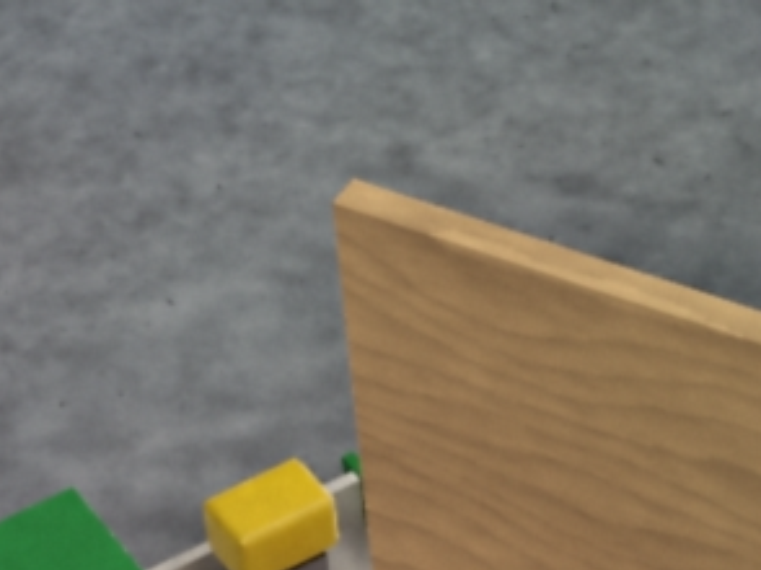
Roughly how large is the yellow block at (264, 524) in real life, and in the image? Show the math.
True size ≈ 2.6 cm
Endpoints: (212, 551), (328, 493)
Size in pixels = √((328 - 212)² + (551 - 493)²) = 130 px
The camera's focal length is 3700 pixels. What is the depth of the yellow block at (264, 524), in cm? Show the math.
Depth = focal length × true size / size in pixels = 3700 × 2.6 / 130 = 74.0 cm
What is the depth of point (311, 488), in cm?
70.7
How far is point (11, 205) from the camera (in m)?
0.835
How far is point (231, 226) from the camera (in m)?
0.823
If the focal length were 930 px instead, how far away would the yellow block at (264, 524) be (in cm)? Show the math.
Depth = focal length × true size / size in pixels = 930 × 2.6 / 130 = 18.6 cm
